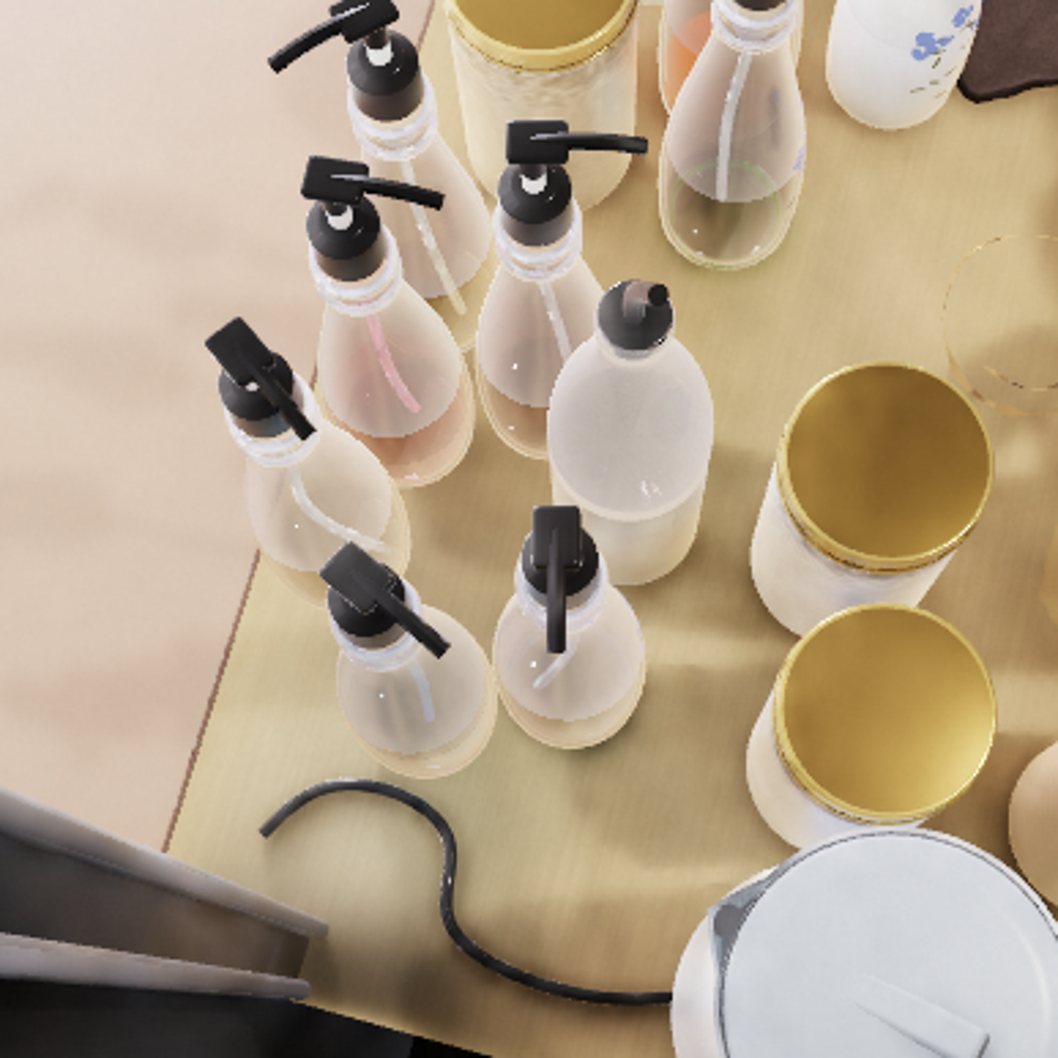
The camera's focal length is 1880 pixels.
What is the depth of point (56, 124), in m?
1.012
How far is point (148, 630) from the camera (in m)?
0.945
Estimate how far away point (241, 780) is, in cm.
92.6
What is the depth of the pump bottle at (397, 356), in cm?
85.2
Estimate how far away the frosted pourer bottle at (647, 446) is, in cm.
79.4
